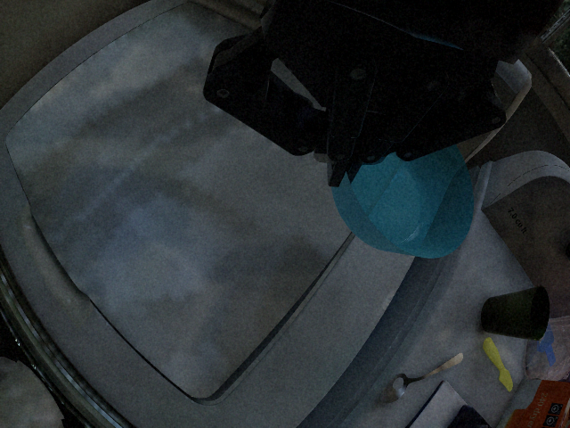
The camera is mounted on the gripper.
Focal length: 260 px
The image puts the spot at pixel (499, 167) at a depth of 37 centimetres.
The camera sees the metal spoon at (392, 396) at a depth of 24 centimetres.
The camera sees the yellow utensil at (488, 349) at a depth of 28 centimetres.
